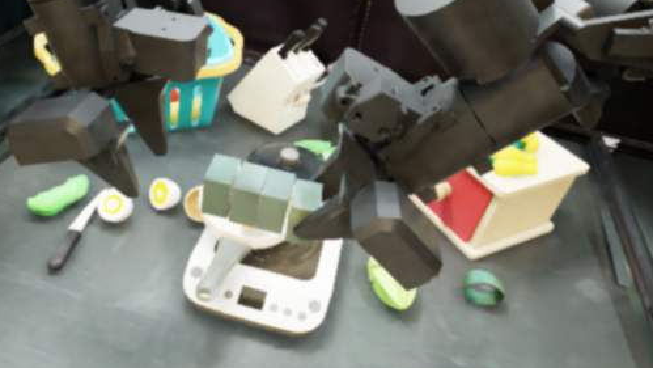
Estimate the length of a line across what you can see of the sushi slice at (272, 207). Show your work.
Actual span ≈ 5.1 cm
Edge pixels: (266, 231), (282, 170)
Apparent span = sqrt((282 - 266)^2 + (231 - 170)^2) = 63 px
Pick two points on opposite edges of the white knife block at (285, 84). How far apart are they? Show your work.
Actual span ≈ 13.9 cm
Edge pixels: (252, 121), (313, 54)
Apparent span = sqrt((313 - 252)^2 + (121 - 54)^2) = 91 px
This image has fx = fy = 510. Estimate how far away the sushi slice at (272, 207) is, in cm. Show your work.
Distance from the camera = focal length * actual span / apparent span = 510 * 5.1 / 63 = 41.3 cm
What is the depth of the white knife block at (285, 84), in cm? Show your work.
Distance from the camera = focal length * actual span / apparent span = 510 * 13.9 / 91 = 77.9 cm
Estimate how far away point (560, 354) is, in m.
0.541
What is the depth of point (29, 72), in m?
0.872
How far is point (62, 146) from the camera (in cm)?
31.3
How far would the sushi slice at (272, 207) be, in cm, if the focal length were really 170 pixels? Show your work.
Distance from the camera = focal length * actual span / apparent span = 170 * 5.1 / 63 = 13.8 cm
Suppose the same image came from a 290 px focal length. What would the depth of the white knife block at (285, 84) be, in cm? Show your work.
Distance from the camera = focal length * actual span / apparent span = 290 * 13.9 / 91 = 44.3 cm
